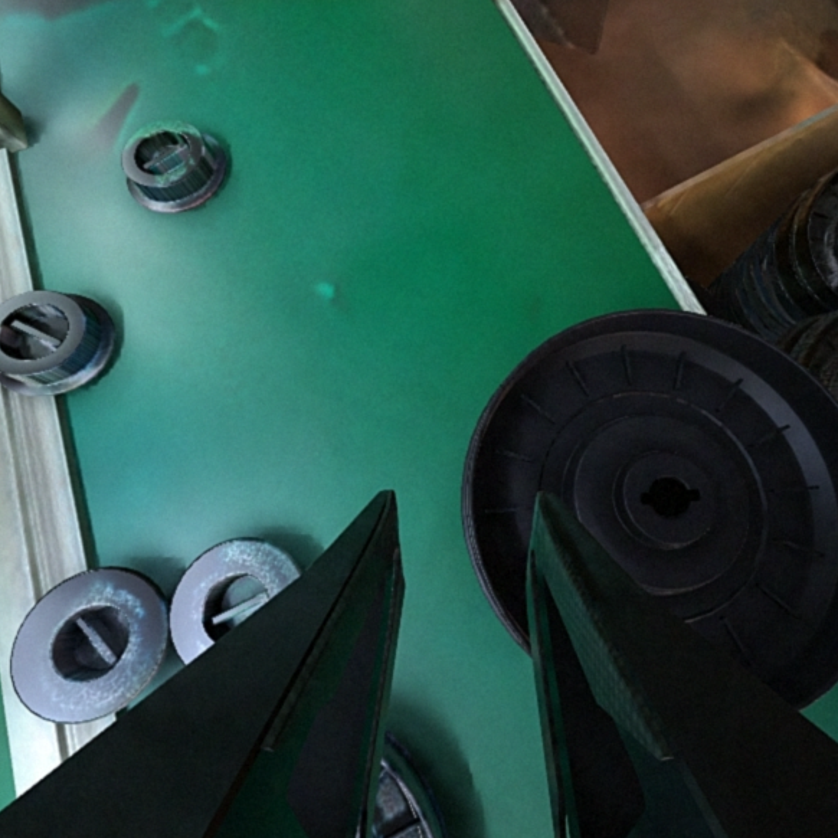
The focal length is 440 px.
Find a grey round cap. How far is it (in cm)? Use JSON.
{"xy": [61, 670], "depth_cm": 17.7}
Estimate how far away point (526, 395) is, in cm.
17.4
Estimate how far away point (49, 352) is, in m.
0.223
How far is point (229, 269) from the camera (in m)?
0.246
